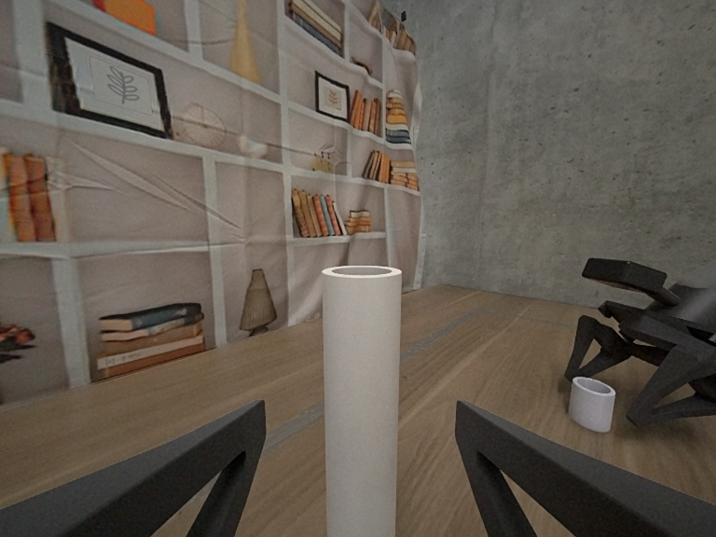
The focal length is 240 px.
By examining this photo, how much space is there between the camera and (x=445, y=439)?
0.799ft

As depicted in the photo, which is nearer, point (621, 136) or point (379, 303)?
point (379, 303)

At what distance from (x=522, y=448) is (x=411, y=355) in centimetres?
38.3

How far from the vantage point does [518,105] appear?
74.9 centimetres

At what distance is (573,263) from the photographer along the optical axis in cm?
69.5

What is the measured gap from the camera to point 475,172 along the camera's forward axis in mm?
855

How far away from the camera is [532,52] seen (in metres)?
0.713

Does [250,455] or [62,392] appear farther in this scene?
[62,392]

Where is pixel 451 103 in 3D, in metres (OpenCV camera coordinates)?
(0.341, -0.602, 0.888)

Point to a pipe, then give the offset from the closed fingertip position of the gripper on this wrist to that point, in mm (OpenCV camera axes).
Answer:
[367,433], offset (2, -1, -10)

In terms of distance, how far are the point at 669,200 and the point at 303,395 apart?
89.2 centimetres

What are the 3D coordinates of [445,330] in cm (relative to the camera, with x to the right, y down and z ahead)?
(18.6, 13.3, 52.2)

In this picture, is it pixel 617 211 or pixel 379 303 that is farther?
pixel 617 211

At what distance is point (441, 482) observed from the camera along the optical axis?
0.660 ft

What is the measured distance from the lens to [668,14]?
542 millimetres

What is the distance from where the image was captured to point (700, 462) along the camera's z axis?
21.9 centimetres

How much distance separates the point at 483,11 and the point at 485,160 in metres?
0.468

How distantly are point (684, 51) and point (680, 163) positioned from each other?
237 millimetres

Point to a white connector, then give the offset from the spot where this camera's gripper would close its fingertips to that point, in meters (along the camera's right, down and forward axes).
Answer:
[585,405], offset (0.237, 0.092, 0.171)
